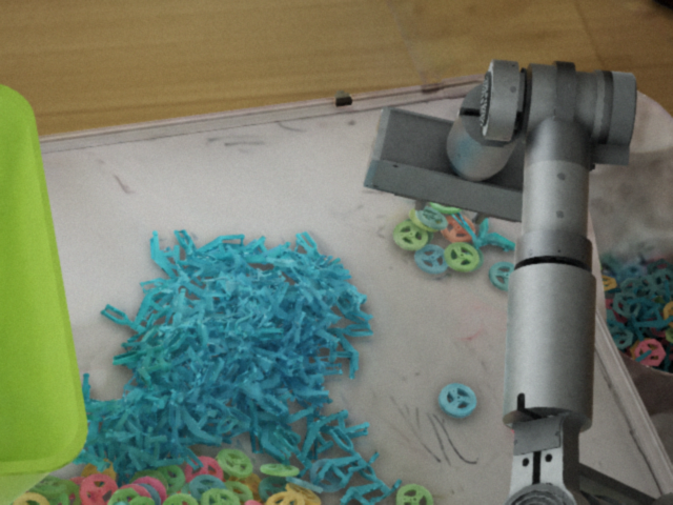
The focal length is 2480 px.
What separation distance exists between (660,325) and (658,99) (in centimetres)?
53.1

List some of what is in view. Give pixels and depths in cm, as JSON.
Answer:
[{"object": "green disc", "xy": [425, 492], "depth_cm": 195.8}, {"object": "green wheel", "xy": [419, 245], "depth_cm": 210.7}]

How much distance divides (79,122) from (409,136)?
959 mm

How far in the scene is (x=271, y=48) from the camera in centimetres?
288.8

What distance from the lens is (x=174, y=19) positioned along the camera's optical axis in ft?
9.477

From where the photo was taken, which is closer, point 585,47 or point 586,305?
point 586,305

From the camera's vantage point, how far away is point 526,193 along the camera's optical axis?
66.92 inches

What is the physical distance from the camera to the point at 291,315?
6.604 feet

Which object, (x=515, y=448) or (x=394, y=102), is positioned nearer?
(x=515, y=448)

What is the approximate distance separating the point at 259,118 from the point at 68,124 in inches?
24.80

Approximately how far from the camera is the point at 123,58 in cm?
283.6

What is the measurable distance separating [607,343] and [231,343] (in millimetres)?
334

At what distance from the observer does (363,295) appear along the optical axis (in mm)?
2059

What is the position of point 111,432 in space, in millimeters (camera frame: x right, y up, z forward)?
(-172, -138, 1895)

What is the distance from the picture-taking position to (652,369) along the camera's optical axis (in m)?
2.265

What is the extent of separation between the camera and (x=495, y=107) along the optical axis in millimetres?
1706

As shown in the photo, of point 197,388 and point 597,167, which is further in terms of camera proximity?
point 597,167

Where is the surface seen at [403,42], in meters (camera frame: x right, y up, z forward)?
(0.079, 0.248, 2.934)
